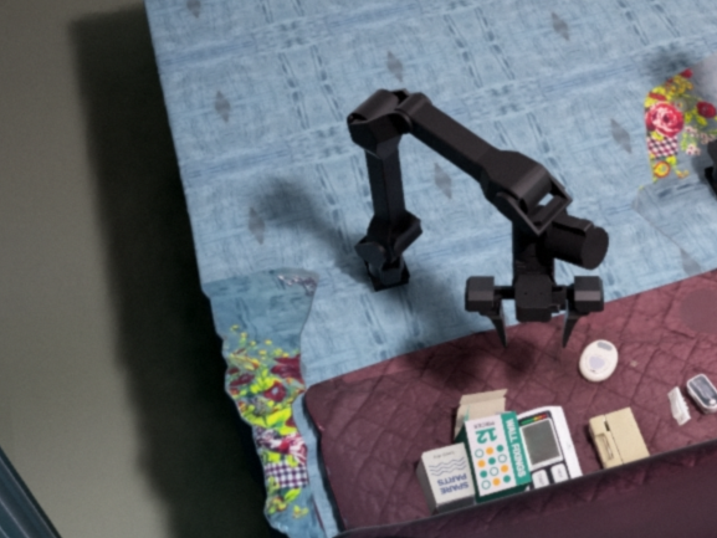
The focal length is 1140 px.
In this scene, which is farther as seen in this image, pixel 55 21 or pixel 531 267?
pixel 55 21

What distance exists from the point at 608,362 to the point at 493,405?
0.203m

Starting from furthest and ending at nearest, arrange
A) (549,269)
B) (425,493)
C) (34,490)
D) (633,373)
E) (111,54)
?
(111,54) → (34,490) → (633,373) → (425,493) → (549,269)

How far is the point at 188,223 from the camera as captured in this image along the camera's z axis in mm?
2664

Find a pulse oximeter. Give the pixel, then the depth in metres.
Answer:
(705,392), 1.706 metres

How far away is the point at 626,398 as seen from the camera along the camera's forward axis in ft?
5.747

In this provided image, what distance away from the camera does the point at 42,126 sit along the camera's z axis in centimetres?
287.2

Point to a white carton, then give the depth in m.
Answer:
(442, 486), 1.623 m

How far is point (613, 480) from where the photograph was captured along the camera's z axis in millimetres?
1553

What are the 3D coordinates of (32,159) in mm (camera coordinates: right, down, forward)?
(-794, -267, 2808)

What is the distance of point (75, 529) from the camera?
2237 millimetres

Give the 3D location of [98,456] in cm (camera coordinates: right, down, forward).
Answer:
(-52.3, 37.8, 232.6)

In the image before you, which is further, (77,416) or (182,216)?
(182,216)

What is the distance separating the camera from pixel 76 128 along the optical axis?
286.0 centimetres

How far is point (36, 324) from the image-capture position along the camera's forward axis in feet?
8.276

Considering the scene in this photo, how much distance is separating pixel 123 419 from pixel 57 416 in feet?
0.454

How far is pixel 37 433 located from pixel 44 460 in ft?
0.217

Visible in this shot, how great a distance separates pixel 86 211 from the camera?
2701 mm

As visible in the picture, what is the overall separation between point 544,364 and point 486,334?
10.5cm
